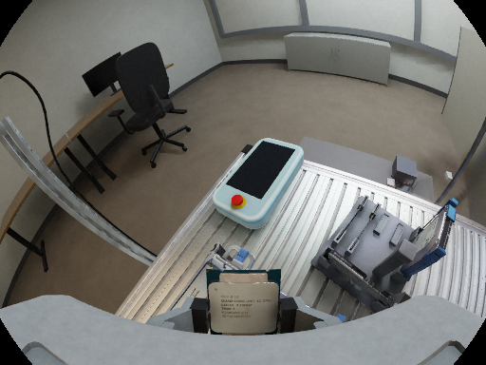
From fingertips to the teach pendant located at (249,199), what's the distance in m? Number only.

0.338

